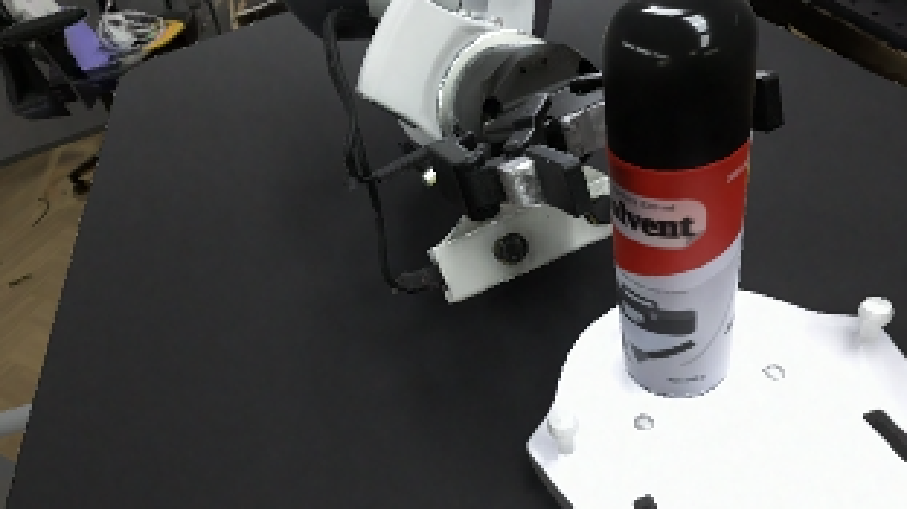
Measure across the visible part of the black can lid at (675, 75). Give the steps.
Actual size ≈ 4.9 cm
Endpoints: (602, 75), (755, 75)
Size in pixels = 755 − 602 = 153 px
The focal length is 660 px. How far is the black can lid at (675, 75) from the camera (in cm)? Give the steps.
Distance from the camera = focal length × actual size / size in pixels = 660 × 4.9 / 153 = 21.1 cm
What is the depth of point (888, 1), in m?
0.582
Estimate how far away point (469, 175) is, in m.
0.272
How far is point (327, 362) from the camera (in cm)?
43.3
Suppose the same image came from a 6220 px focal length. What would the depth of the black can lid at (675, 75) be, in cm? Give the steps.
Distance from the camera = focal length × actual size / size in pixels = 6220 × 4.9 / 153 = 199.2 cm
